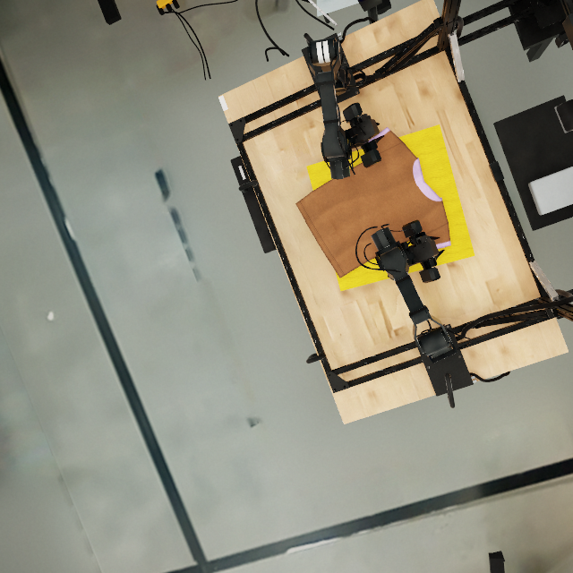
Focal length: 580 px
> From this vantage point, how far off is the board seen at (434, 163) in metres? Leave out the unit.
1.81
> Between the board seen at (434, 163) and the spot at pixel (529, 331), how far is it in metres? Leave out the unit.
0.63
> How far off is the spot at pixel (339, 119) from whoever took this picture in metres? Leave out the unit.
1.57
> Now find how far the spot at pixel (412, 131) is from the box seen at (555, 190). Use metres. Leave out the unit.
0.48
> What's the distance to the box seen at (555, 190) from the camera position in metres? Leave out the unit.
1.81
> Distance between the spot at pixel (350, 191) and the spot at pixel (416, 145) please
Use metres. Leave out the unit.
0.25
> What's the camera depth reading for the spot at pixel (350, 191) in metres? Leave out the unit.
1.86
> Could you estimate how far the spot at pixel (321, 258) is from the camera in metres? Leave out the unit.
2.01
